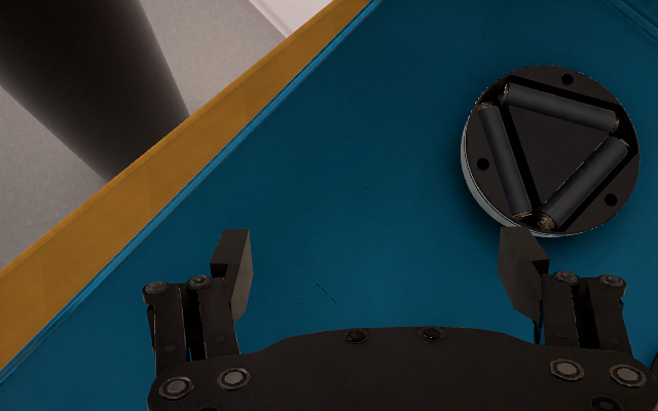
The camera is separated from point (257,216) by 9.8 inches.
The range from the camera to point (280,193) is 9.9 inches.
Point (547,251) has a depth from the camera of 10.0 inches.
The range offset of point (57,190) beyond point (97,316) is 21.5 inches.
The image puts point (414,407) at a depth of 4.2 inches.
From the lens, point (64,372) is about 9.1 inches away.
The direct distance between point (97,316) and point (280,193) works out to 3.3 inches.
